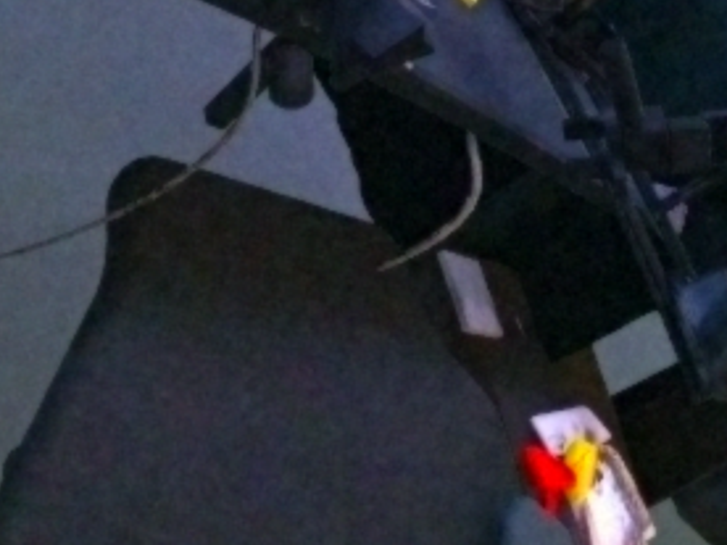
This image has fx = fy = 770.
Estimate how far from the lens the white box at pixel (464, 301) is.
=> About 100 centimeters.
Let me know whether the surface at (567, 238) is farther from the camera than 250 centimeters.
=> No.
How far back from the lens is the surface at (164, 230)?
=> About 64 centimeters.
Estimate how far from the lens the surface at (285, 201) is.
=> About 79 centimeters.
Compute the depth of the surface at (251, 354) in camera coordinates.
=> About 64 centimeters.
At what distance from the camera does the surface at (196, 222) appear?
=> About 67 centimeters.
Identify whichever of the surface at (312, 298) and the surface at (430, 77) lies farther from the camera.
=> The surface at (312, 298).
